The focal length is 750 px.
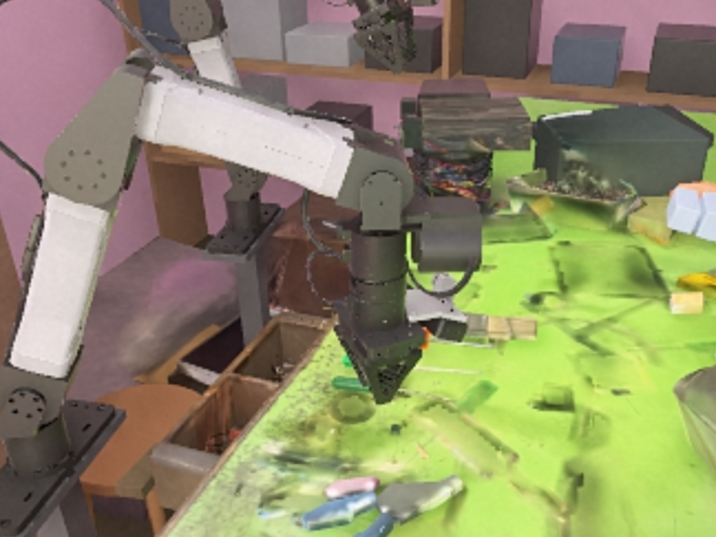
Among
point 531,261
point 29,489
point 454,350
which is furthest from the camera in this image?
point 531,261

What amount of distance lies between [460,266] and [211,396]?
1.775 feet

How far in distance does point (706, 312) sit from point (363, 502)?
0.626m

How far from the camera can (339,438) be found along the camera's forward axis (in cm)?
86.8

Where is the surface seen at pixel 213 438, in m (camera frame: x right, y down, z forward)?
(-0.218, 0.259, 1.142)

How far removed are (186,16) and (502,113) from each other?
1.806 feet

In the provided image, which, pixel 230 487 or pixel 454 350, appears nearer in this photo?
pixel 230 487

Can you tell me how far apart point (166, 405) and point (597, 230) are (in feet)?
2.961

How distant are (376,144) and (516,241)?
0.670m

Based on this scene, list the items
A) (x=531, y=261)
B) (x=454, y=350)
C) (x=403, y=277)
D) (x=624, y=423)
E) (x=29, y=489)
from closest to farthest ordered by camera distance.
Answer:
(x=403, y=277) < (x=29, y=489) < (x=624, y=423) < (x=454, y=350) < (x=531, y=261)

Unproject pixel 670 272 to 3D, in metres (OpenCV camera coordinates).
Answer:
(0.505, 0.007, 1.190)

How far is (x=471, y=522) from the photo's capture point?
74.7 centimetres

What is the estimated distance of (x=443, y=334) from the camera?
78.4 cm

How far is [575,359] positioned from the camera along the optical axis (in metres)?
0.990

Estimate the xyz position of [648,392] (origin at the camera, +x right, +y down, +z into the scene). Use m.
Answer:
(0.365, 0.155, 0.922)

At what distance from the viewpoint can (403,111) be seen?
4.608ft

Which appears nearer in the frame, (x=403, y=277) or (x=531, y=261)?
(x=403, y=277)

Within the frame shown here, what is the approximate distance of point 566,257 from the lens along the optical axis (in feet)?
4.093

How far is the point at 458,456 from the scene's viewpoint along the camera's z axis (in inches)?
32.81

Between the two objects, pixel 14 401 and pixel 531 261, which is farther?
pixel 531 261

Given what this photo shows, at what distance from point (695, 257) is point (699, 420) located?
0.531 metres

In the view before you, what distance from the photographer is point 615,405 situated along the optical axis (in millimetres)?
901

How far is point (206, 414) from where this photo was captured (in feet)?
3.650
